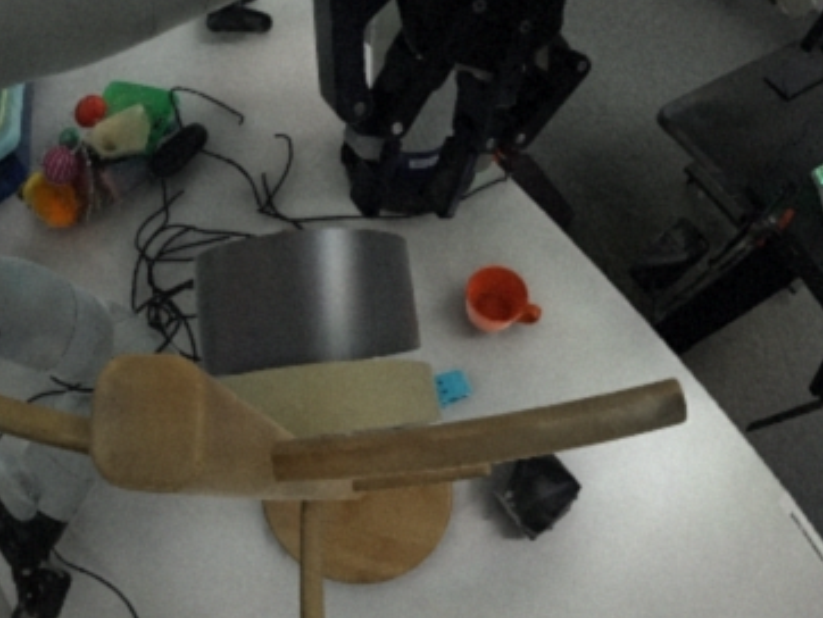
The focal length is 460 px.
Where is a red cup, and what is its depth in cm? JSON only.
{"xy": [492, 296], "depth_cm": 45.8}
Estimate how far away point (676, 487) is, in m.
0.392
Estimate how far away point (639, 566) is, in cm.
35.1
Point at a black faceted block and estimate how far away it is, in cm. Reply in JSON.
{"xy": [542, 482], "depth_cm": 33.8}
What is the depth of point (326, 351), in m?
0.154
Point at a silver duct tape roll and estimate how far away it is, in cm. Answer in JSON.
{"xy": [321, 319], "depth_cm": 15.5}
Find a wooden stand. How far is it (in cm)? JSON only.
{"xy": [189, 446], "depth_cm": 4.9}
